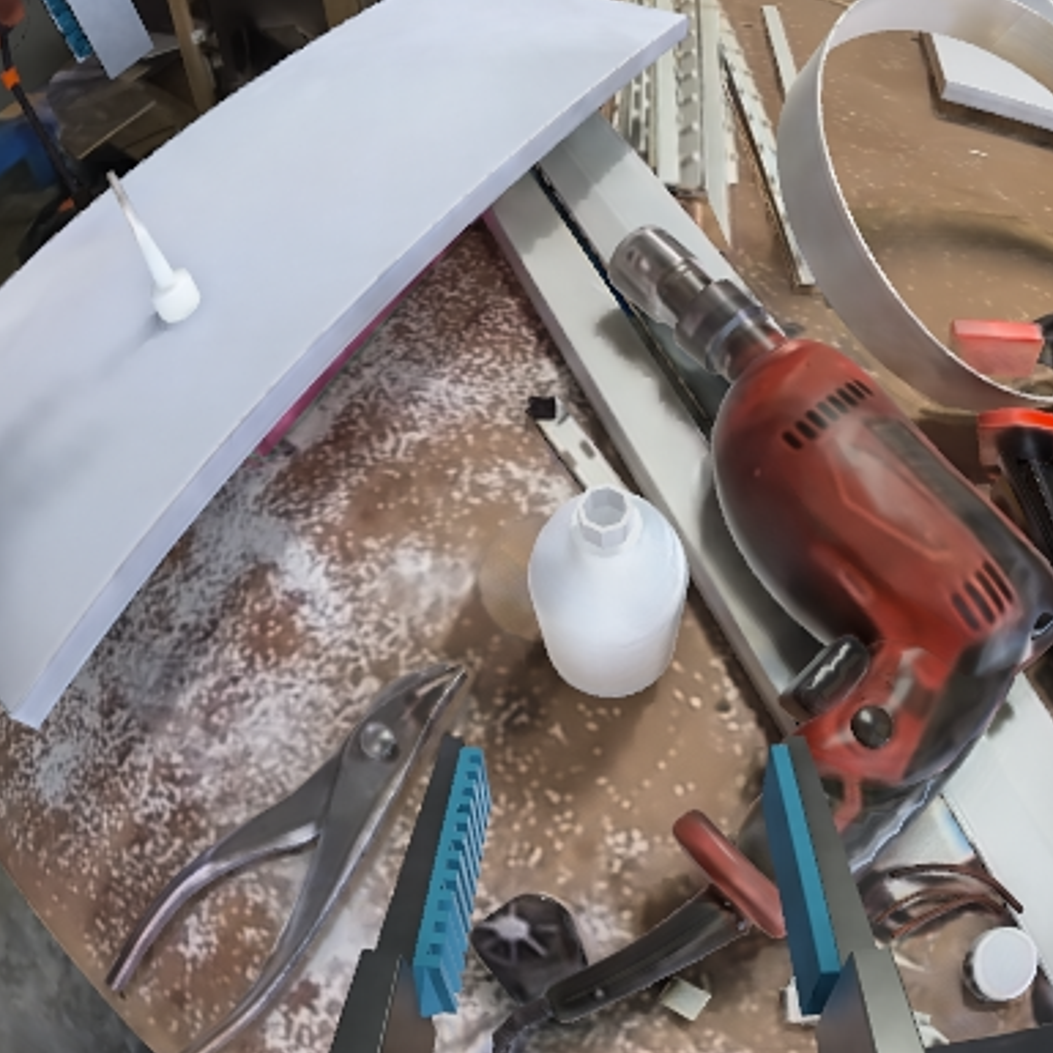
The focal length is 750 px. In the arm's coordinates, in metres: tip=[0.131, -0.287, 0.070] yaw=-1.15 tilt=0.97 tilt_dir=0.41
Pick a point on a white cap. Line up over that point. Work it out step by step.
White cap: at (994, 958)
Spot straight below the gripper: (617, 833)
Gap right in the picture ~ 0.135 m
Gap up in the picture ~ -0.060 m
Picture right, in the arm's axes = (cos(yaw), sin(yaw)) = (cos(-1.15), sin(-1.15)) = (0.408, -0.913)
Picture up, in the arm's axes = (-sin(yaw), cos(yaw)) = (0.913, 0.408)
Move = gap right * picture right + gap up * picture up = 0.135 * (0.408, -0.913) + (-0.060) * (0.913, 0.408) = (0.000, -0.148) m
Goal = tip + move = (0.131, -0.287) + (0.000, -0.148) = (0.131, -0.435) m
Length of the move = sqrt(0.000**2 + (-0.148)**2) = 0.148 m
Lined up before moving (within 0.02 m)? 0.148 >= 0.02, so no
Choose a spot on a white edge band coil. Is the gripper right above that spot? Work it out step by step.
White edge band coil: at (810, 173)
Spot straight below the gripper: (617, 833)
Gap right in the picture ~ 0.083 m
Gap up in the picture ~ 0.248 m
Picture right, in the arm's axes = (cos(yaw), sin(yaw)) = (cos(-1.15), sin(-1.15)) = (0.408, -0.913)
Picture up, in the arm's axes = (-sin(yaw), cos(yaw)) = (0.913, 0.408)
Move = gap right * picture right + gap up * picture up = 0.083 * (0.408, -0.913) + 0.248 * (0.913, 0.408) = (0.260, 0.025) m
Goal = tip + move = (0.131, -0.287) + (0.260, 0.025) = (0.391, -0.262) m
Length of the move = sqrt(0.260**2 + 0.025**2) = 0.261 m
Lined up (within 0.02 m)? 0.261 >= 0.02, so no
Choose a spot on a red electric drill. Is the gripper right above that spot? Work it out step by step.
Red electric drill: at (857, 556)
Spot straight below the gripper: (617, 833)
Gap right in the picture ~ 0.077 m
Gap up in the picture ~ 0.079 m
Picture right, in the arm's axes = (cos(yaw), sin(yaw)) = (cos(-1.15), sin(-1.15)) = (0.408, -0.913)
Picture up, in the arm's axes = (-sin(yaw), cos(yaw)) = (0.913, 0.408)
Move = gap right * picture right + gap up * picture up = 0.077 * (0.408, -0.913) + 0.079 * (0.913, 0.408) = (0.104, -0.038) m
Goal = tip + move = (0.131, -0.287) + (0.104, -0.038) = (0.235, -0.325) m
Length of the move = sqrt(0.104**2 + (-0.038)**2) = 0.111 m
Lined up (within 0.02 m)? 0.111 >= 0.02, so no
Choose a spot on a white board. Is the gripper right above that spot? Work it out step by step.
White board: at (307, 173)
Spot straight below the gripper: (617, 833)
Gap right in the picture ~ -0.147 m
Gap up in the picture ~ 0.263 m
Picture right, in the arm's axes = (cos(yaw), sin(yaw)) = (cos(-1.15), sin(-1.15)) = (0.408, -0.913)
Picture up, in the arm's axes = (-sin(yaw), cos(yaw)) = (0.913, 0.408)
Move = gap right * picture right + gap up * picture up = -0.147 * (0.408, -0.913) + 0.263 * (0.913, 0.408) = (0.180, 0.242) m
Goal = tip + move = (0.131, -0.287) + (0.180, 0.242) = (0.311, -0.045) m
Length of the move = sqrt(0.180**2 + 0.242**2) = 0.302 m
Lined up (within 0.02 m)? 0.302 >= 0.02, so no
